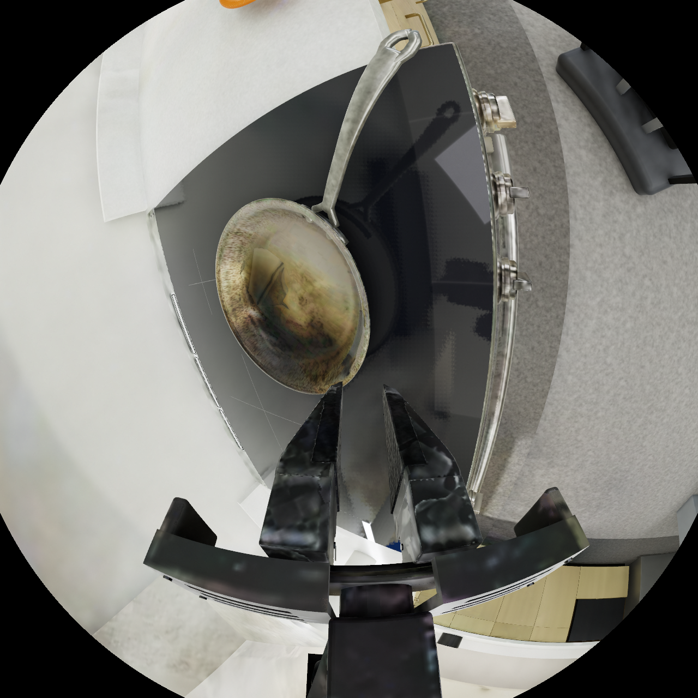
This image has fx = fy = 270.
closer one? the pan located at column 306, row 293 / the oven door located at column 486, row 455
The pan
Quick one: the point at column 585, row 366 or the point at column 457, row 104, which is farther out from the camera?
The point at column 585, row 366
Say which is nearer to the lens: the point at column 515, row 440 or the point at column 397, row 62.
The point at column 397, row 62
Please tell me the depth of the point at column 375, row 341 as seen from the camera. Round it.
0.25 m
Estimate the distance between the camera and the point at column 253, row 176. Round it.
0.23 m
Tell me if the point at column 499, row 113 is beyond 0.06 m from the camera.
Yes
